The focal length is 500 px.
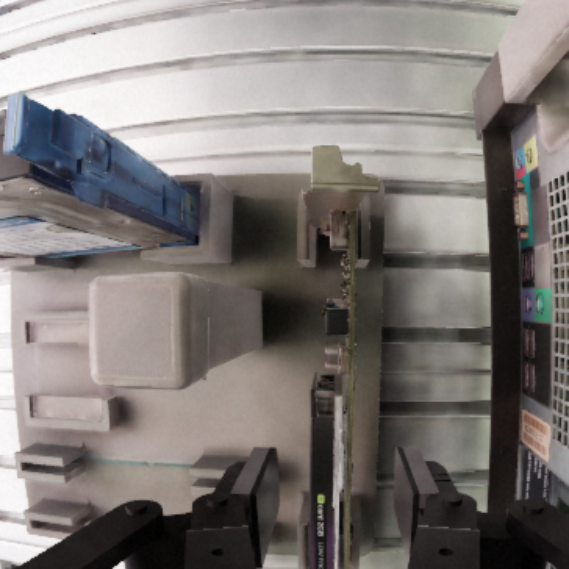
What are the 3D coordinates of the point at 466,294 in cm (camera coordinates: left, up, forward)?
(-9.6, -0.4, 25.4)

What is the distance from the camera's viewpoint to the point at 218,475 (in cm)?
23.3

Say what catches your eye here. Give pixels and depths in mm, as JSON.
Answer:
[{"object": "hard drive", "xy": [19, 174], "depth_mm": 119}, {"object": "graphics card", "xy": [346, 191], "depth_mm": 137}]

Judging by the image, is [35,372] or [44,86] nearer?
[35,372]

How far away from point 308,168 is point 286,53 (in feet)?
0.26

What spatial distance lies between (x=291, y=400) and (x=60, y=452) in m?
0.14

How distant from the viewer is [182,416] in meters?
0.26

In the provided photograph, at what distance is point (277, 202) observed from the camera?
261 mm

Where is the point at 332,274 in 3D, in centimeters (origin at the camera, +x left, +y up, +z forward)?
(-2.4, 0.5, 25.5)

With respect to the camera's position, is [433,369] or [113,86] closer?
[433,369]

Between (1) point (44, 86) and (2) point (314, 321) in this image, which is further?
(1) point (44, 86)

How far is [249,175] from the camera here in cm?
26.3

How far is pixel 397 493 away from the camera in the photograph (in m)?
0.14

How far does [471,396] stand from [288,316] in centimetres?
10.7

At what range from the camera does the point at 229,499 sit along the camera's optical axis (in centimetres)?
11.0

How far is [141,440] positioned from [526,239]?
0.23m

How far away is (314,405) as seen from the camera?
0.18m

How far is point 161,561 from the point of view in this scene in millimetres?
99
